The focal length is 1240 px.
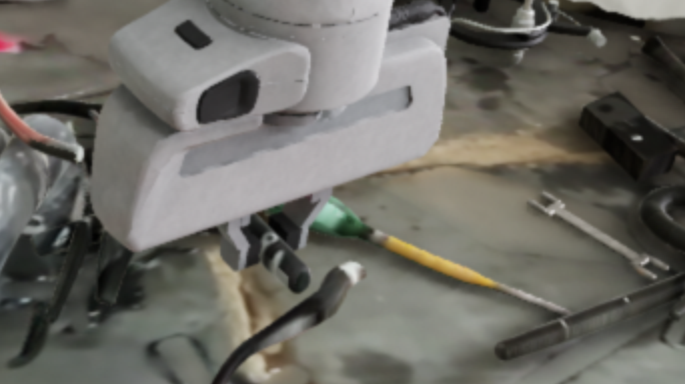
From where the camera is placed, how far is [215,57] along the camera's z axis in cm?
55.2

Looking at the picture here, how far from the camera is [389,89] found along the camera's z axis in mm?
644

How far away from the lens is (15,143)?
0.784 metres

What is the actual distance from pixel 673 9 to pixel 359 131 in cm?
52.3

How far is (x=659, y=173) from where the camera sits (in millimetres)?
921

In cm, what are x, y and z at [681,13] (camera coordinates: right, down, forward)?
(28.0, -14.9, 107.9)

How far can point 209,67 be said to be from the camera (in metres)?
0.548

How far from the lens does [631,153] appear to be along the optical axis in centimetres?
91.2

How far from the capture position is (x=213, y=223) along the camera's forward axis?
0.616 metres

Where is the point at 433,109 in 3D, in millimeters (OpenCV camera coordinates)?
(48, -44, 677)

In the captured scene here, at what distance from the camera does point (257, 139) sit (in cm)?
60.6
